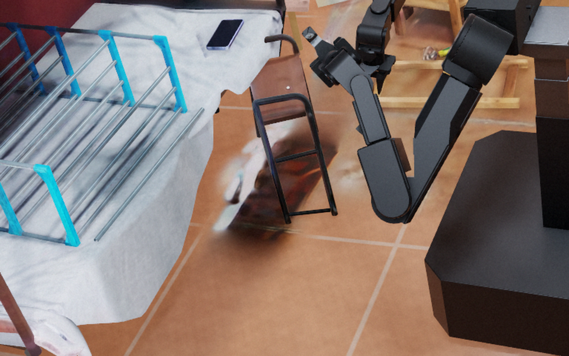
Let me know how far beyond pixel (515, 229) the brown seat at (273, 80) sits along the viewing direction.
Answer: Roughly 0.6 meters
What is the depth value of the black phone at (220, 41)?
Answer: Roughly 3.3 meters
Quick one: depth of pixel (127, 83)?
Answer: Roughly 3.1 meters
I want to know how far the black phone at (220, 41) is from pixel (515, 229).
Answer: Roughly 1.1 meters
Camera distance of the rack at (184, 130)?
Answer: Roughly 3.0 meters
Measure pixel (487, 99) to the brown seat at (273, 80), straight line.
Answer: Roughly 0.7 meters
